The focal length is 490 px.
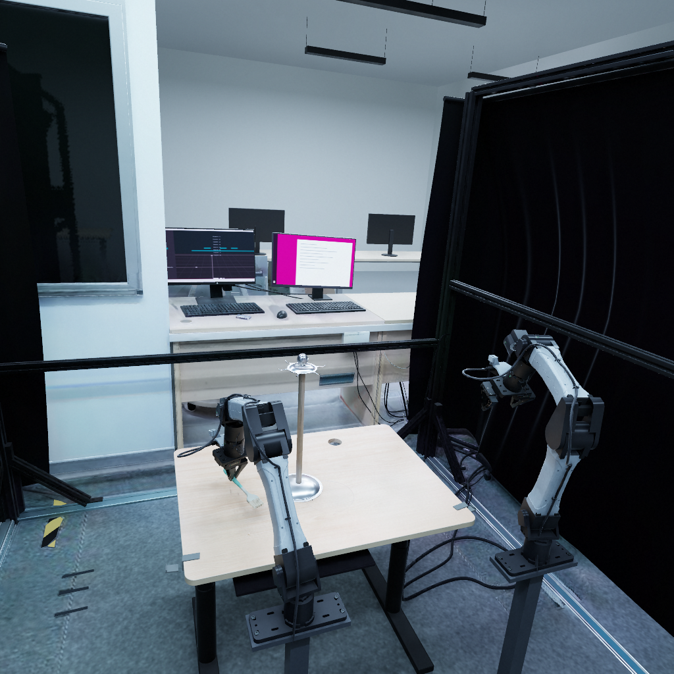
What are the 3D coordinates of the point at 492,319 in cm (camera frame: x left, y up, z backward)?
(-88.8, 9.9, -279.8)

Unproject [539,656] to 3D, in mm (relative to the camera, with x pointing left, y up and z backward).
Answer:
(-688, -1086, -1667)

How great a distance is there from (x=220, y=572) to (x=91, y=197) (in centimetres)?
173.8

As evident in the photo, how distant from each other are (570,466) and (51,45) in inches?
92.81

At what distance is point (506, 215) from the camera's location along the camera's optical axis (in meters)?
2.519

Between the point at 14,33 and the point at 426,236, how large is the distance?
6.340ft

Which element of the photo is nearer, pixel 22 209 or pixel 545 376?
pixel 545 376

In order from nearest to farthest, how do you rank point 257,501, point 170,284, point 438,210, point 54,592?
point 257,501 < point 54,592 < point 438,210 < point 170,284

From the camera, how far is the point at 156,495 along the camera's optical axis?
2347 mm

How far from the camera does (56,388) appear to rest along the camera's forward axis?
235.5 centimetres

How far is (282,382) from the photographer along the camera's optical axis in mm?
2746

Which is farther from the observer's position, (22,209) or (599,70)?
(22,209)

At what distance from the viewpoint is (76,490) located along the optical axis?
2.194 meters

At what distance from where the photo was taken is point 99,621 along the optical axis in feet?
5.556

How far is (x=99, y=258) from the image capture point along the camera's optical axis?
7.351 ft

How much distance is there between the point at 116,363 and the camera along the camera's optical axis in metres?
2.099

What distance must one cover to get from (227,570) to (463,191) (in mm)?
1964
